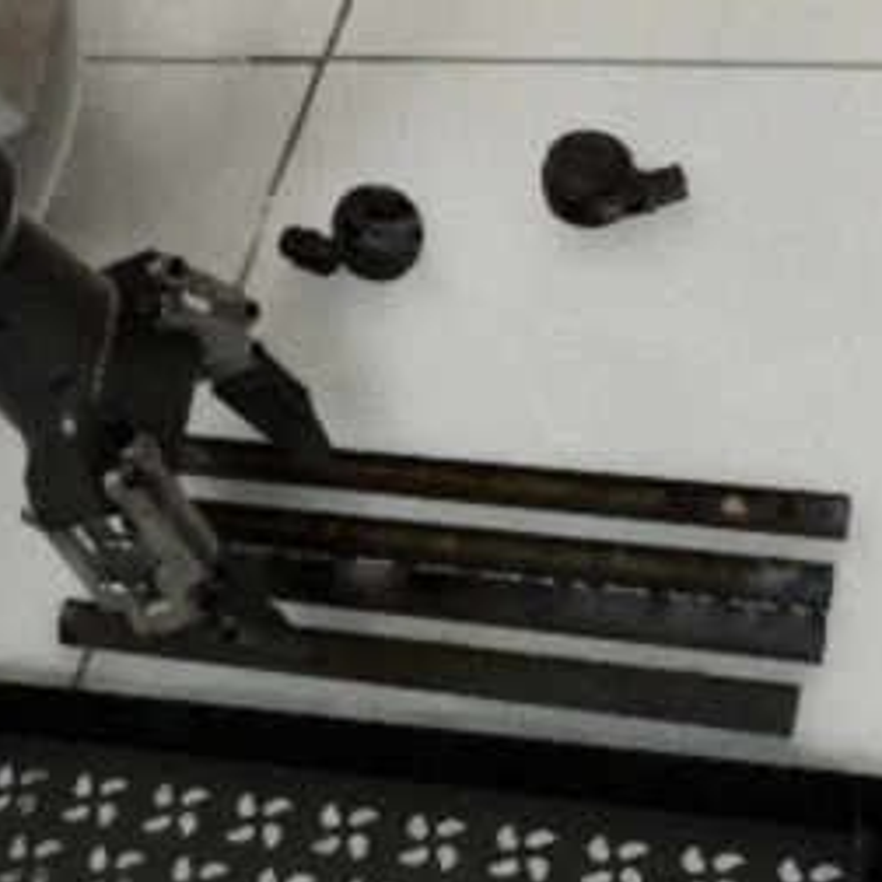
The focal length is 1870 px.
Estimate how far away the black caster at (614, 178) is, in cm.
80.3
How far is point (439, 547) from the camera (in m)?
0.708
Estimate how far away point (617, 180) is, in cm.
80.0
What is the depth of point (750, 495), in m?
0.693
